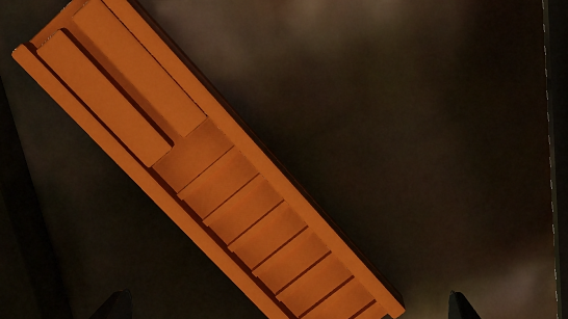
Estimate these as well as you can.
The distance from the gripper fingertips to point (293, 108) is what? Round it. 3 centimetres
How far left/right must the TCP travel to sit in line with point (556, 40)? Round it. Right 5 centimetres
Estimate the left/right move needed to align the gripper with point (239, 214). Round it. Left 1 centimetre
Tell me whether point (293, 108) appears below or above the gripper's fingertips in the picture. Above
